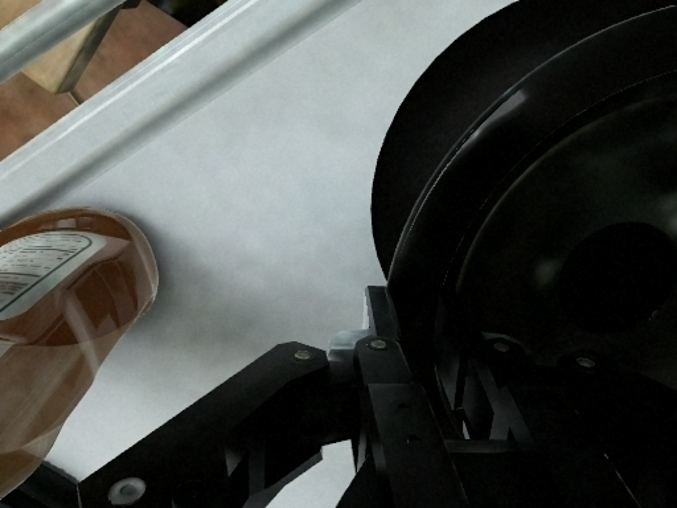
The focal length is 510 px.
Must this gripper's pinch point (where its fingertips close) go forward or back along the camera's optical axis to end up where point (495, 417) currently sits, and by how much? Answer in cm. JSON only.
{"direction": "back", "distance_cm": 6.3}

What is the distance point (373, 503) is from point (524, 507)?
0.024 m

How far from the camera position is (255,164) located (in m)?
0.222

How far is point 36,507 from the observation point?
0.326 metres

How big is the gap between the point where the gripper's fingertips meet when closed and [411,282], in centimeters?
1.6

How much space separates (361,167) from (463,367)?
0.114m

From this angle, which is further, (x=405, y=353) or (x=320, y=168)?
(x=320, y=168)

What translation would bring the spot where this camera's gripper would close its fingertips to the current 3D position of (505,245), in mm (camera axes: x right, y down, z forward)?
(39, -23, 19)

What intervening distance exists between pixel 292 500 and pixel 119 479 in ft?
0.796

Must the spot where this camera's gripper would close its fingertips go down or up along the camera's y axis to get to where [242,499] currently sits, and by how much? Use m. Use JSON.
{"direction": "down", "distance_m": 0.029}

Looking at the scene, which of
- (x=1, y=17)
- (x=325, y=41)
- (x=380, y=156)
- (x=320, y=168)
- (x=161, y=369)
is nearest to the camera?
(x=325, y=41)

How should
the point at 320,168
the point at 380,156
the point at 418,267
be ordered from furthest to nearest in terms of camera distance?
the point at 380,156 > the point at 320,168 > the point at 418,267

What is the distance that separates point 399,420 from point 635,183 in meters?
0.148

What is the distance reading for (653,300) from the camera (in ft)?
0.679

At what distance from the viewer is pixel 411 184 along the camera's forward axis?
11.30 inches

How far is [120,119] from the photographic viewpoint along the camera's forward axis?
20.4 centimetres

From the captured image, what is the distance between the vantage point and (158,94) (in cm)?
20.1

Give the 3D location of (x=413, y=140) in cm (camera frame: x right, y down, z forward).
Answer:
(4.1, -6.1, 27.9)

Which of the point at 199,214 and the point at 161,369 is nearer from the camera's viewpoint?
the point at 199,214

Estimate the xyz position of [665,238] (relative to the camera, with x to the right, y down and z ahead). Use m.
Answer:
(0.126, -0.006, 0.198)

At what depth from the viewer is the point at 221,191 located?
8.89 inches

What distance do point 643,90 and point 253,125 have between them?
140 millimetres

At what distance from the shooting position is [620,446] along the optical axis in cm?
12.0

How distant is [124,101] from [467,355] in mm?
161

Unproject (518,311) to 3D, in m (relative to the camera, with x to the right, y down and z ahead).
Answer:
(0.071, 0.023, 0.203)

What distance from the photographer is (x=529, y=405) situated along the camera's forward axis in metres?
0.096

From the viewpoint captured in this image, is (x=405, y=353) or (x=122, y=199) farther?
(x=122, y=199)
